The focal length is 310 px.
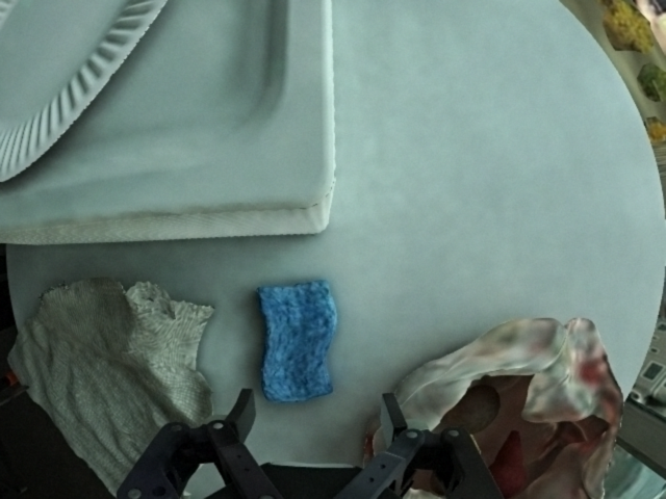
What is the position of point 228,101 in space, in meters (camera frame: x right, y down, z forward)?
(-0.043, -0.061, 0.113)

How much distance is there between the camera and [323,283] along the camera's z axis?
265mm

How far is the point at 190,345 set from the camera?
0.884ft

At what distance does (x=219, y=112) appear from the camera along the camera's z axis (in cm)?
11.3

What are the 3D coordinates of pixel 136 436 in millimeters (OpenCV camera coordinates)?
(-239, 228, 277)

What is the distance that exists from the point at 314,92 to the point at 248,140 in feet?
0.105

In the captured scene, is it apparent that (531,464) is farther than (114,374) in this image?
Yes

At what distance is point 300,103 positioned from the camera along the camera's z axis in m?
0.110

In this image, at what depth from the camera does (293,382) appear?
264 mm

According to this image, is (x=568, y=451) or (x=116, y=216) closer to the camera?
(x=116, y=216)

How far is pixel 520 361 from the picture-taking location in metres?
0.197

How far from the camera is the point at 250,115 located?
0.372ft

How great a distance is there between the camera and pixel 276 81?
111mm

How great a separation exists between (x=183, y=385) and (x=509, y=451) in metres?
0.366

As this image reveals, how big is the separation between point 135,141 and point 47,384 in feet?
1.312

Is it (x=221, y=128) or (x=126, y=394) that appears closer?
(x=221, y=128)

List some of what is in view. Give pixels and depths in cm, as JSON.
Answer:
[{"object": "grey towel", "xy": [144, 370], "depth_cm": 23.9}]

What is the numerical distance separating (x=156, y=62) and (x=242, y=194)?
0.082 metres
